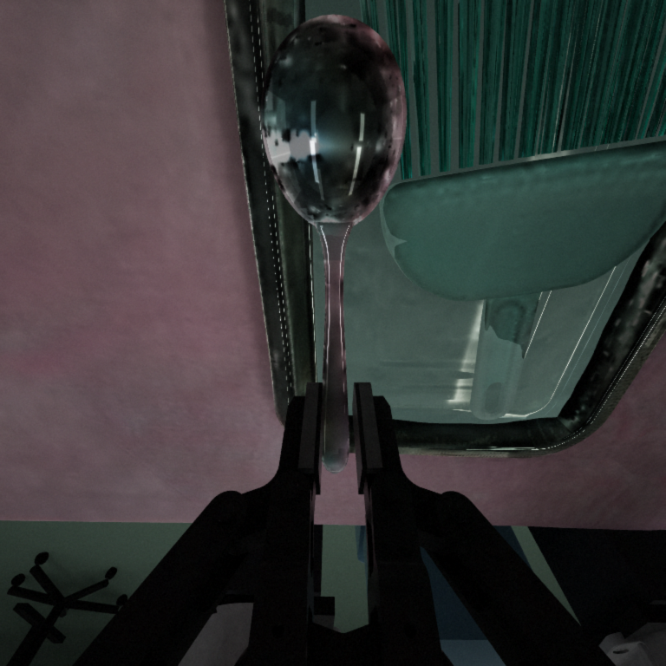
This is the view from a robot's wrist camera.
From this vantage point, how far off is the silver spoon @ x=336, y=83?
Approx. 72 mm
What is the distance between the green brush @ x=584, y=196 and the silver spoon @ x=336, y=83, measured point to point?
Approx. 108 mm
distance camera the green brush @ x=584, y=196
Approx. 117 mm
